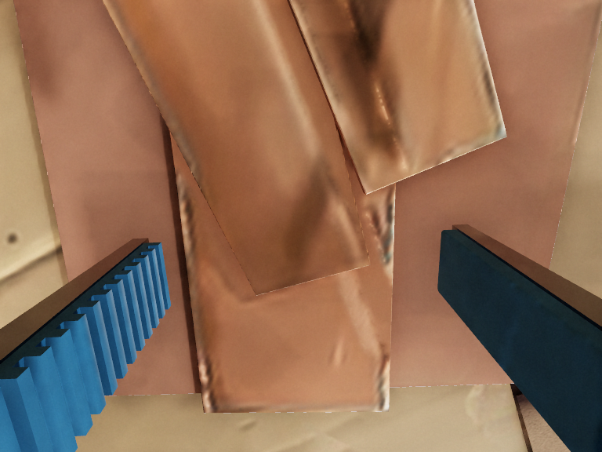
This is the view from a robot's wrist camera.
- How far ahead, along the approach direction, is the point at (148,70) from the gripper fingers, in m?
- Approximately 0.017 m.
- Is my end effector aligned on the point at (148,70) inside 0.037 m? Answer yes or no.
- No.
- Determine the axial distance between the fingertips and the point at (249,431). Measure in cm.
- Approximately 2.7 cm.
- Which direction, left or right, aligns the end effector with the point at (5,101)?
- Left.
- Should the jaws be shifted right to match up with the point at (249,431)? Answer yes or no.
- No.
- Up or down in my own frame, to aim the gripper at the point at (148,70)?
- Up.
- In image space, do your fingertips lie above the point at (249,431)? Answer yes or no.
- Yes.
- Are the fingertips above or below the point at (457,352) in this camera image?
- Above.
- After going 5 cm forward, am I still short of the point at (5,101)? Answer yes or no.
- No.
